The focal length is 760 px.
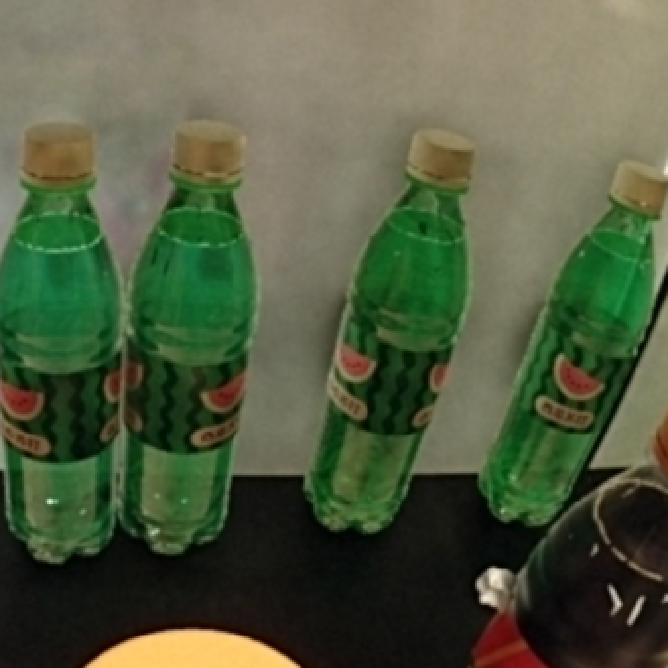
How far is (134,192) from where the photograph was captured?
1.184 feet

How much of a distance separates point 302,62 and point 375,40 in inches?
1.46

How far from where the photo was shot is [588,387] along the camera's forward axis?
41.9cm

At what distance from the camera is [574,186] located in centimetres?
41.8

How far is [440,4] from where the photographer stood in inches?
13.58

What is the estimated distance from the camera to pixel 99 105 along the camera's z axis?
33.3 cm

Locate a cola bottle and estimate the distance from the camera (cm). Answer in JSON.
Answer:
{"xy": [562, 605], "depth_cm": 21.4}

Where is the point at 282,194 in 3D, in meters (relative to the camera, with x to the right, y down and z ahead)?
(-0.025, -0.071, 0.381)

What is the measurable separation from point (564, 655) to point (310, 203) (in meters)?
0.253

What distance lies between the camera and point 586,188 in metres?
0.421

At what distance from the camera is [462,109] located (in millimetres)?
378

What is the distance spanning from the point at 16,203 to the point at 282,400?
7.64 inches

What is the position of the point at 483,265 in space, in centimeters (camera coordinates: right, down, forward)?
(8.7, -3.9, 43.3)

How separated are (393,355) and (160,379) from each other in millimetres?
114

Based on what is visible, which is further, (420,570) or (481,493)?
(481,493)

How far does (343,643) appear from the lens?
383 mm
